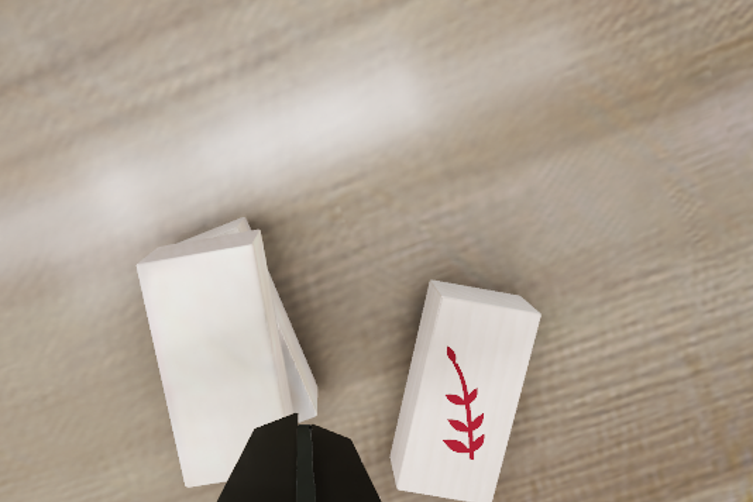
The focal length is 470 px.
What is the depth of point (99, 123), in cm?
13.7
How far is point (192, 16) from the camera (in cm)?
13.3
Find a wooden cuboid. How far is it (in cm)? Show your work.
Location: (457, 437)
Edges: (440, 496), (487, 290)
Apparent size = √((487 − 440)² + (496 − 290)²) = 211 px
Physical size ≈ 6.2 cm
Depth = focal length × physical size ÷ apparent size = 470 × 6.2 ÷ 211 = 13.8 cm
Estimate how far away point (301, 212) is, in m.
0.140
